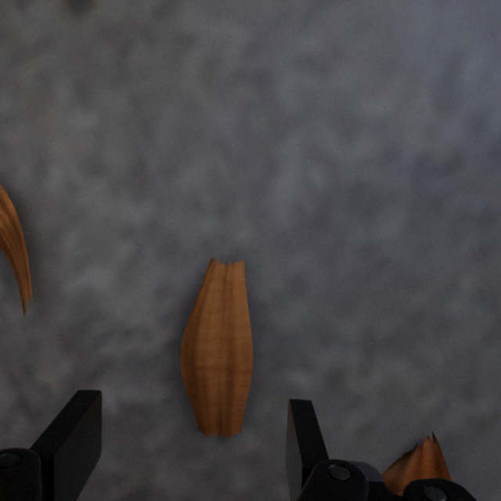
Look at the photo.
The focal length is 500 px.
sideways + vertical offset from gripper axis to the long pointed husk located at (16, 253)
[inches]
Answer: 2.9 inches to the left / 1.8 inches up
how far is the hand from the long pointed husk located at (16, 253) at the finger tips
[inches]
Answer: 3.9 inches
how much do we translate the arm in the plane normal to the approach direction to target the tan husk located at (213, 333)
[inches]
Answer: 0.1 inches to the right / 0.6 inches up
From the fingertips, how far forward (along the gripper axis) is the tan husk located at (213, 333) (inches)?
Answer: 1.7 inches
